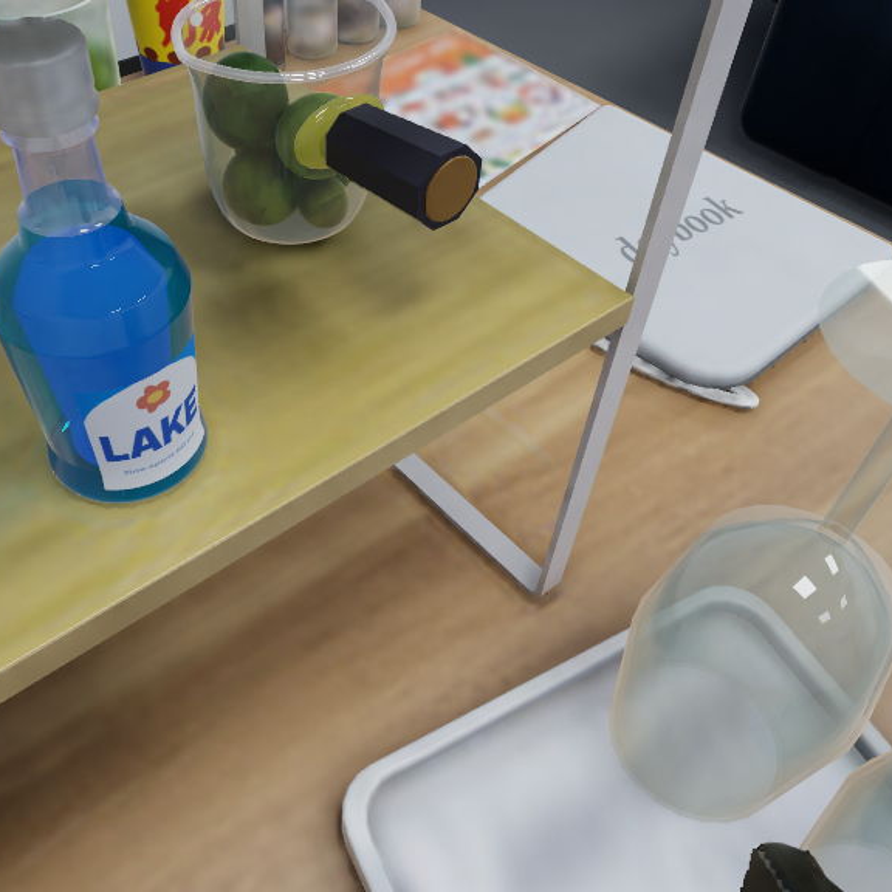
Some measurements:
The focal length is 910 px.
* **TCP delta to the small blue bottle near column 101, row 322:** 4.2 cm left, 2.2 cm up, 10.4 cm forward
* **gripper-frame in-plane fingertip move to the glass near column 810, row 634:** 13.4 cm right, 7.9 cm down
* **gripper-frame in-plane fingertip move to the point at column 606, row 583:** 12.4 cm right, 16.1 cm down
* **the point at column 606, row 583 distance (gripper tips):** 33.1 cm
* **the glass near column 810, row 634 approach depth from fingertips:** 13.2 cm
